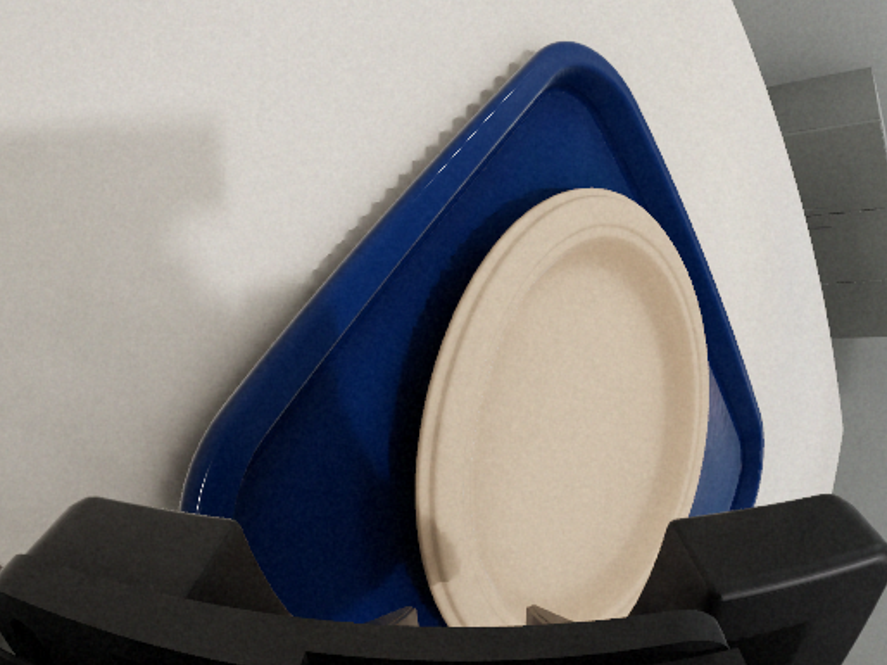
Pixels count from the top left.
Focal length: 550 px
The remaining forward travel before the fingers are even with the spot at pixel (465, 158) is 0.087 metres.
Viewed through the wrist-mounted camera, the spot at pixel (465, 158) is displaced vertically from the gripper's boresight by 0.117 metres up.
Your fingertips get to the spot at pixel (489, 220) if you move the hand 0.007 metres right, 0.091 metres up and 0.110 metres forward.
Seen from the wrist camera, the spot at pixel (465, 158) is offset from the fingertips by 0.002 metres left.
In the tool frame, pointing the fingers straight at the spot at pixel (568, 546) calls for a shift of 0.045 metres right and 0.059 metres down.
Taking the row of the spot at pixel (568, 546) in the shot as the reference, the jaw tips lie below it.
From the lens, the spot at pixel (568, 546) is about 0.235 metres away.
